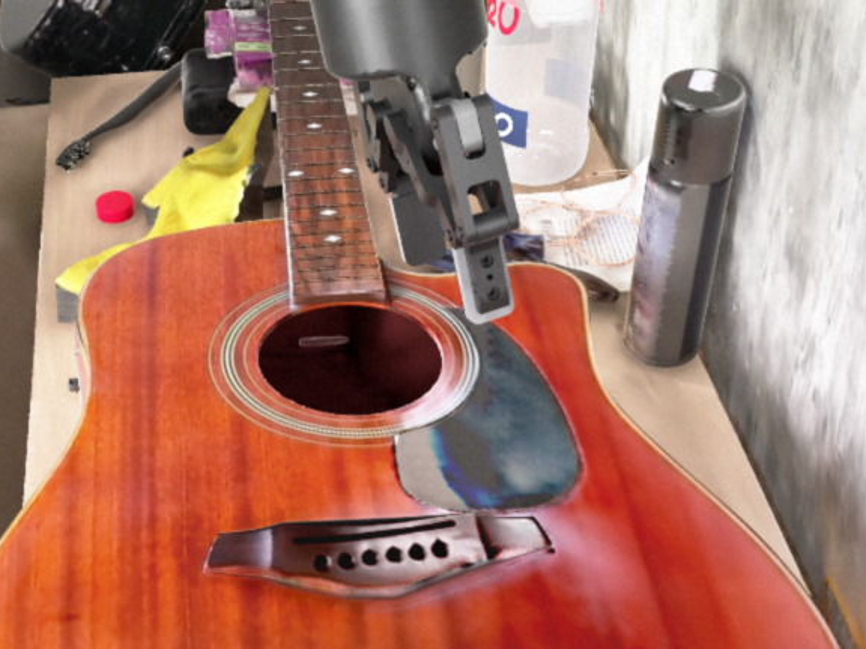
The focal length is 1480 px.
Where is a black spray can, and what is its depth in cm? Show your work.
Position in the image: (687, 227)
Edges: (634, 258), (713, 270)
Apparent span = sqrt((713 - 634)^2 + (270 - 258)^2) = 80 px
Actual span: about 5.0 cm
Distance from the camera = focal length * actual span / apparent span = 1480 * 5.0 / 80 = 92.5 cm
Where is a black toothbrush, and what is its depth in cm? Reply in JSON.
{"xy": [128, 114], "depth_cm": 121.6}
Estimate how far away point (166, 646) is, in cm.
63.9
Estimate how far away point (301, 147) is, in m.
0.989
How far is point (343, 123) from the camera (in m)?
1.017
